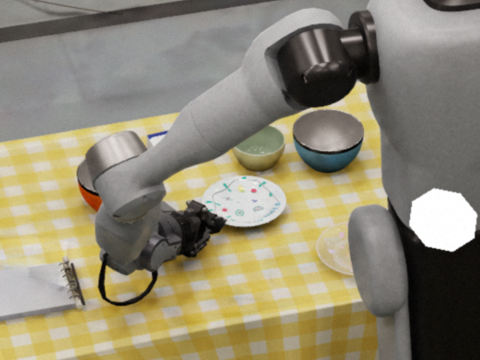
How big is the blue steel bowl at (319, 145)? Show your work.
Real size ≈ 11.7 cm
Opposite edges: (294, 140), (362, 140)
Apparent size = 362 - 294 = 68 px
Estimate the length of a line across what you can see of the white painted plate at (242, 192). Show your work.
Real size ≈ 14.1 cm
Opposite edges: (201, 201), (286, 201)
Apparent size = 286 - 201 = 85 px
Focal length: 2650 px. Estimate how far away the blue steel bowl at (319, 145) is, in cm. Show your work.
Distance = focal length * real size / apparent size = 2650 * 11.7 / 68 = 456.0 cm
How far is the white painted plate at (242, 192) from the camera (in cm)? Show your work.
Distance = focal length * real size / apparent size = 2650 * 14.1 / 85 = 439.6 cm
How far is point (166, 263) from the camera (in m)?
4.353
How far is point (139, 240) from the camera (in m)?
3.978
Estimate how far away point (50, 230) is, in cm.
441.2
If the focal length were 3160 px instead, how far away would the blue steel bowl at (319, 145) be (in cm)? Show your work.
Distance = focal length * real size / apparent size = 3160 * 11.7 / 68 = 543.7 cm
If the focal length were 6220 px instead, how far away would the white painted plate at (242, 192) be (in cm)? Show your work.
Distance = focal length * real size / apparent size = 6220 * 14.1 / 85 = 1031.8 cm
